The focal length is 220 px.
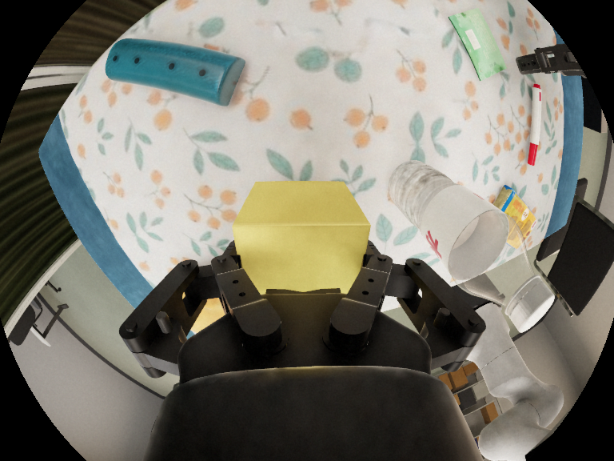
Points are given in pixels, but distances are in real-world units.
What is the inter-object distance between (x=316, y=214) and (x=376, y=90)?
7.06 inches

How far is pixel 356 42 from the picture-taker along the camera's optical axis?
0.553 feet

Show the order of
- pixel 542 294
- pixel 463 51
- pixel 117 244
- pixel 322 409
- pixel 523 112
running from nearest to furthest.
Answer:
1. pixel 322 409
2. pixel 542 294
3. pixel 463 51
4. pixel 523 112
5. pixel 117 244

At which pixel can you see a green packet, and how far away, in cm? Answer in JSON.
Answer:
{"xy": [481, 62], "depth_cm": 15.8}

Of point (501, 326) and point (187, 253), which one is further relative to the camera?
point (501, 326)

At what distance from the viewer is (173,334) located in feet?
0.216

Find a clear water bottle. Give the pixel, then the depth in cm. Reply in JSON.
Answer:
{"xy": [460, 236], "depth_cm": 12.2}

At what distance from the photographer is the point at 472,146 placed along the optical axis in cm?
22.7

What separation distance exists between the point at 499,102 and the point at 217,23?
0.372 m

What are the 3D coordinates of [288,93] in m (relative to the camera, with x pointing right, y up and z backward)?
(-0.020, 0.144, -0.200)

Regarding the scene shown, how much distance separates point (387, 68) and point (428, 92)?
0.058 m

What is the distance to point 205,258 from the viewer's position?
1.024 ft

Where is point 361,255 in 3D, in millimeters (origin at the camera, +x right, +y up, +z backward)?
(30, -14, -118)

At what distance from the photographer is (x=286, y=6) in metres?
0.144

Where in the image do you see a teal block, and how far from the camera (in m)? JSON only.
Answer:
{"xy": [141, 66], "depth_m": 0.134}

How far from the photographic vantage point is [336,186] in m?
0.157

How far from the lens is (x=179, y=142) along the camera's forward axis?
0.720 feet

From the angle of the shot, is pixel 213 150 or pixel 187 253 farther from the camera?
pixel 187 253

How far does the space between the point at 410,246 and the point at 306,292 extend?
0.273 metres

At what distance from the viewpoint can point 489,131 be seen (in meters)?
0.212
